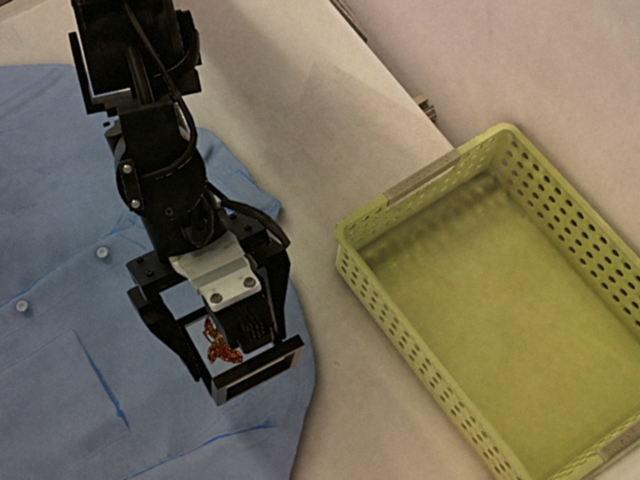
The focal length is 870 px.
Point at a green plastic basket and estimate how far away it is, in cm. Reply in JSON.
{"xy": [451, 289], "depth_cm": 82.8}
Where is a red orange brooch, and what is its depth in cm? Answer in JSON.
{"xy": [223, 350], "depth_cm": 67.9}
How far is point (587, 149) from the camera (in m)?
0.748
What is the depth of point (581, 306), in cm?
81.8
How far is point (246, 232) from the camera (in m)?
0.639
